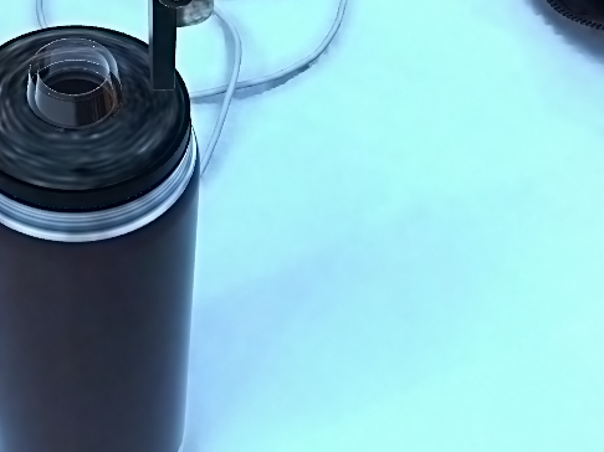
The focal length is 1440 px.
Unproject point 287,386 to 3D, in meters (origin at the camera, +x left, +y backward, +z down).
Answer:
(0.007, -0.677, 0.076)

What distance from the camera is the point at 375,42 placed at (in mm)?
826

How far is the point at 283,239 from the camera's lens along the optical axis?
0.732m

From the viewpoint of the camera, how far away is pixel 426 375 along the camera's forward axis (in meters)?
0.689

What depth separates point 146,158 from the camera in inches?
18.29

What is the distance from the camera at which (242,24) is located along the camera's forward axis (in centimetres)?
82.6

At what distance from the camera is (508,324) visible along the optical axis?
712mm

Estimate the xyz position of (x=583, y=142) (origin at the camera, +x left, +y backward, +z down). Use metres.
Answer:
(-0.152, -0.793, -0.045)

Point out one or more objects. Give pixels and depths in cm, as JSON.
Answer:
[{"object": "dark water bottle", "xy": [78, 358], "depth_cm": 51.9}, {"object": "thin cable", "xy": [221, 117], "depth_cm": 76.1}]

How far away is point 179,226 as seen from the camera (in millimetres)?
492

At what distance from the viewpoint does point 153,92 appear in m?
0.481

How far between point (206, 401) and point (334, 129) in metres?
0.186
